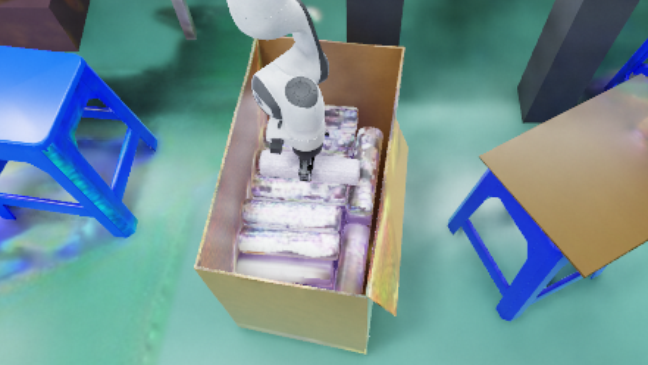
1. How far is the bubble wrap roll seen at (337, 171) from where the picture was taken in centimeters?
around 147 centimeters
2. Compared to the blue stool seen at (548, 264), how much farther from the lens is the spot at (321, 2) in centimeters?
around 86 centimeters
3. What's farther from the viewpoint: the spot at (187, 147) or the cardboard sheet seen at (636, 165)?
the spot at (187, 147)
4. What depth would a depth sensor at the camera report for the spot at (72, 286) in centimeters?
around 175 centimeters
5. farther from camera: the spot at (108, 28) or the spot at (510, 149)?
the spot at (108, 28)
